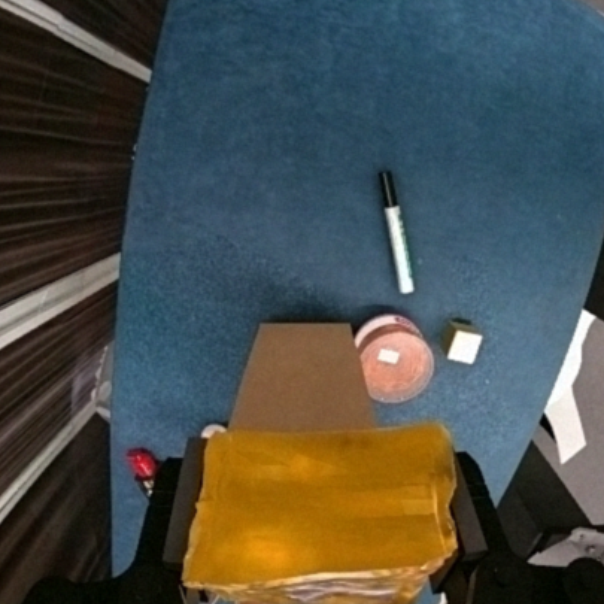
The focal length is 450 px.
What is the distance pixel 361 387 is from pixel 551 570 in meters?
0.294

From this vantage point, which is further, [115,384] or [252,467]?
[115,384]

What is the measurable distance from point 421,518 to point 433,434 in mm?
19

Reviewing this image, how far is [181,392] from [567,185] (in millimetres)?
549

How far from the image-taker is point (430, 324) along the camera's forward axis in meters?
0.525

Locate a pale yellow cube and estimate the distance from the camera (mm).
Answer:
[463,345], 496 mm

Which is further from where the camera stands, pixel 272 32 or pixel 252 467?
pixel 272 32

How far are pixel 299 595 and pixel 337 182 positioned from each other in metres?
0.447

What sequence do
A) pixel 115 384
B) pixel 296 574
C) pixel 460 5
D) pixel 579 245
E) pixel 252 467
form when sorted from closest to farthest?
1. pixel 296 574
2. pixel 252 467
3. pixel 460 5
4. pixel 579 245
5. pixel 115 384

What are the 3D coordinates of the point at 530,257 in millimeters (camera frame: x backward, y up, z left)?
(-499, 50, -277)

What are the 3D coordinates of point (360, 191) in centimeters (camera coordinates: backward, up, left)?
(-48.2, 12.0, -6.4)

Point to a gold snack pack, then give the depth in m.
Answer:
(281,540), 0.074 m

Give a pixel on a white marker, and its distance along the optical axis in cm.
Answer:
(407, 285), 49.4 cm

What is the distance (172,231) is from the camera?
0.499 meters

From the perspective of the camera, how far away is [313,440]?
9.3cm

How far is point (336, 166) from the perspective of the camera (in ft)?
1.556

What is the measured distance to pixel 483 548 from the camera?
7.9cm

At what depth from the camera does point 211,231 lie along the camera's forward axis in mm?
498

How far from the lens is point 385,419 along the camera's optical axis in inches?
22.19

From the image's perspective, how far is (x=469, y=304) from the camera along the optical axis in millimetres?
517
